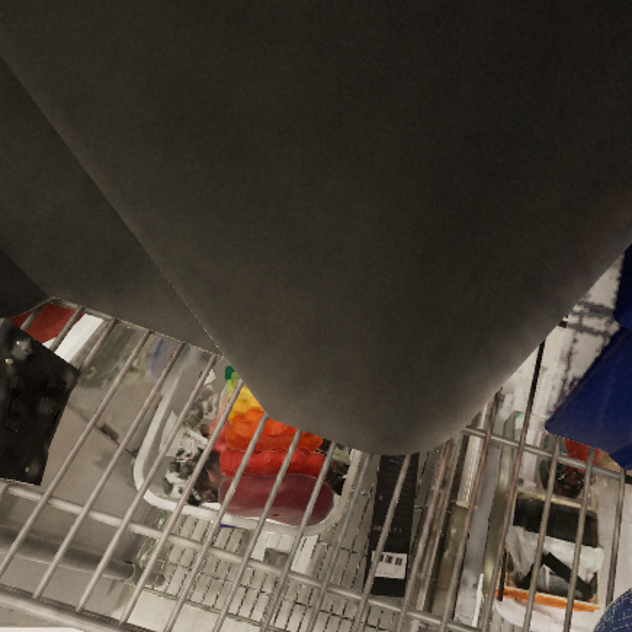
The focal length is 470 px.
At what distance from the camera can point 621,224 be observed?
8.9 centimetres

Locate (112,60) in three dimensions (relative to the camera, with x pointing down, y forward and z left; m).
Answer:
(-0.035, 0.097, 0.028)

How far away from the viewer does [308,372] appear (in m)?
0.173

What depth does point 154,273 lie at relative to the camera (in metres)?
0.220

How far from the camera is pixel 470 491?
70.5 cm

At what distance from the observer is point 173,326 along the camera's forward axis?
262 millimetres

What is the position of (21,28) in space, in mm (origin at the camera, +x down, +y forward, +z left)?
(-39, 102, 42)

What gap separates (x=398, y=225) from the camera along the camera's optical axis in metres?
0.093

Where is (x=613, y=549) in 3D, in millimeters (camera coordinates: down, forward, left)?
(123, 194, -157)

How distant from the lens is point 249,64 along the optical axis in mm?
83

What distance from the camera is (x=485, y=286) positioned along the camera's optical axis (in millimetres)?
100

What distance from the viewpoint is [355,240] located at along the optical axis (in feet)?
0.334
